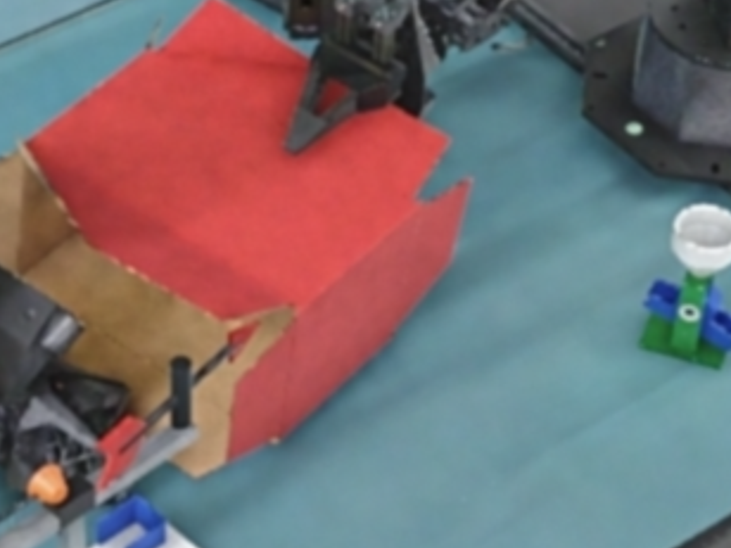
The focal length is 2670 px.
Could you estimate how far point (276, 475) is from the camera? Tell me briefly.

Depth: 5.9 ft.

Compute the depth difference, the toy near (696, 338) minus the vane near (119, 454). Tell me briefly.

Something like 1.0 ft.

What's the z-distance of point (229, 221) from the camera? Tell me briefly.

About 5.7 ft from the camera.

Compute the depth of point (250, 274) in camera coordinates. Tell me briefly.

Maybe 5.6 ft.

the camera and point (698, 290) less than 10 ft apart? Write 1 for yes and 0 for no.

1

What distance is point (482, 537) from the camera at? Tell me briefly.

Close to 5.8 ft.

Give an estimate of the distance between the vane near (119, 454) and the toy near (696, 338). Tell me briefly.

I get 1.6 ft.

